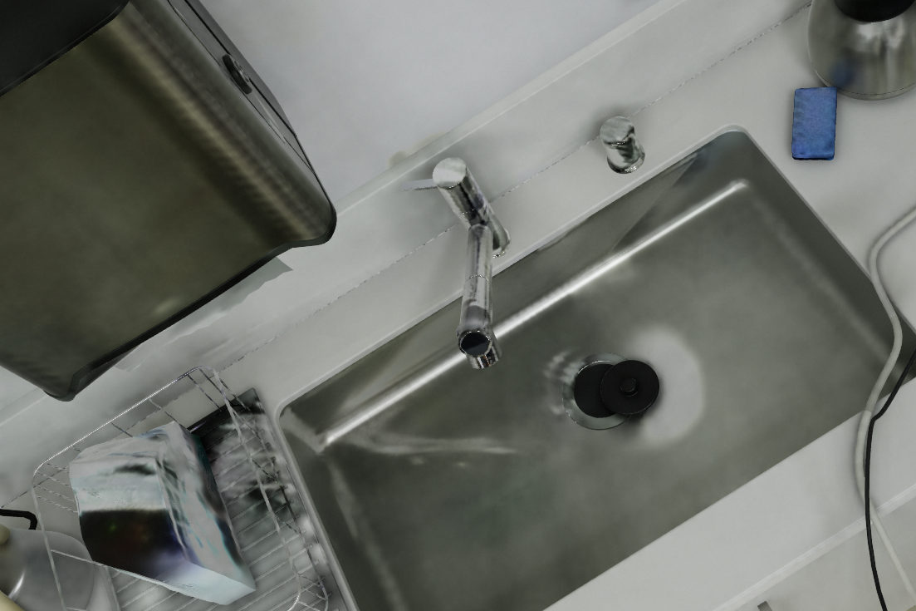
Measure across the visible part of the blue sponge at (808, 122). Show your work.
Actual span ~ 5.3 cm
Opposite edges: (793, 122), (836, 124)
Apparent span = sqrt((836 - 793)**2 + (124 - 122)**2) = 43 px
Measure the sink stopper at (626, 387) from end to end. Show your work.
Actual span ~ 7.8 cm
Opposite edges: (601, 387), (659, 387)
Apparent span = 659 - 601 = 58 px
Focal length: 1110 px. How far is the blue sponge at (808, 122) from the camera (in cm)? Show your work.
Depth = focal length * actual span / apparent span = 1110 * 5.3 / 43 = 136.8 cm
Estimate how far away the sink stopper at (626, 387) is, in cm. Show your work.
Depth = focal length * actual span / apparent span = 1110 * 7.8 / 58 = 149.3 cm
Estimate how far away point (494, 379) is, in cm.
154.6
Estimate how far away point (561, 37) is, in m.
1.360
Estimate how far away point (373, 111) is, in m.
1.302
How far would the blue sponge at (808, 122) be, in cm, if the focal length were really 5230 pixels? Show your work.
Depth = focal length * actual span / apparent span = 5230 * 5.3 / 43 = 644.6 cm
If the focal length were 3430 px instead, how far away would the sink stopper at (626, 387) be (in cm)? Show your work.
Depth = focal length * actual span / apparent span = 3430 * 7.8 / 58 = 461.3 cm
